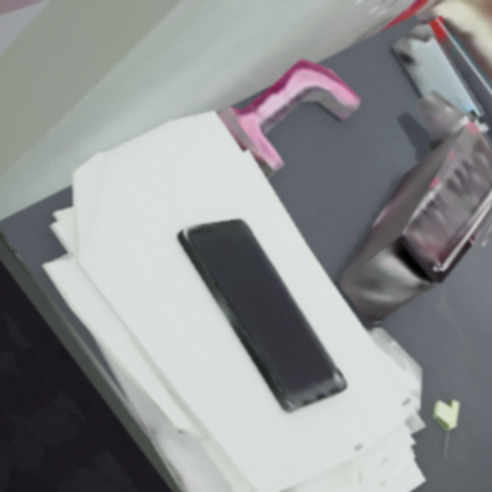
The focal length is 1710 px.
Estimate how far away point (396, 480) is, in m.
1.45
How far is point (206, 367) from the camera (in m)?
1.33
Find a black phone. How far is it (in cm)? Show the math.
Location: (232, 274)
Edges: (206, 223), (318, 401)
Size in pixels = sqrt((318 - 206)^2 + (401 - 223)^2) = 210 px
Actual size: about 17.3 cm
Distance = focal length * actual size / size in pixels = 1710 * 17.3 / 210 = 140.9 cm
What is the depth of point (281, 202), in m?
1.51
